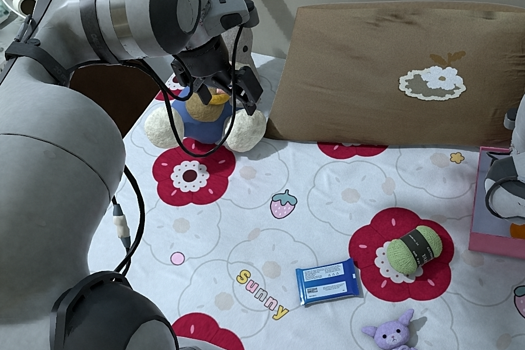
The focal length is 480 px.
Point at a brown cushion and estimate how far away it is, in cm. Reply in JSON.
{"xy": [368, 70], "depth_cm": 107.4}
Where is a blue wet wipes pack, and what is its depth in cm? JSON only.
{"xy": [329, 283], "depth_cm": 103.8}
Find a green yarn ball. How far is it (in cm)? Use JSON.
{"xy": [419, 239], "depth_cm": 100.4}
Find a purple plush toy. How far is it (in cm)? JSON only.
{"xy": [383, 335], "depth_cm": 94.4}
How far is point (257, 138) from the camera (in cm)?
122.1
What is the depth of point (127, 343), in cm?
32.5
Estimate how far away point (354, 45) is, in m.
1.062
